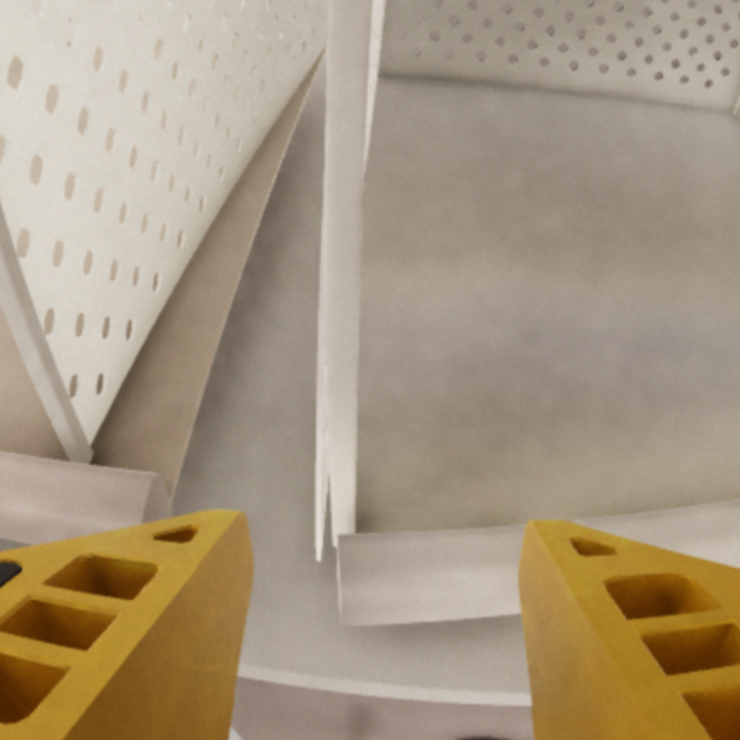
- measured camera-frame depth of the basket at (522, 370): 25.7 cm.
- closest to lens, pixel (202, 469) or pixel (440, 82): Pixel (202, 469).
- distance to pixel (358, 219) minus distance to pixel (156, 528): 3.7 cm.
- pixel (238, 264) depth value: 27.2 cm.
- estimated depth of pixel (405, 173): 36.3 cm.
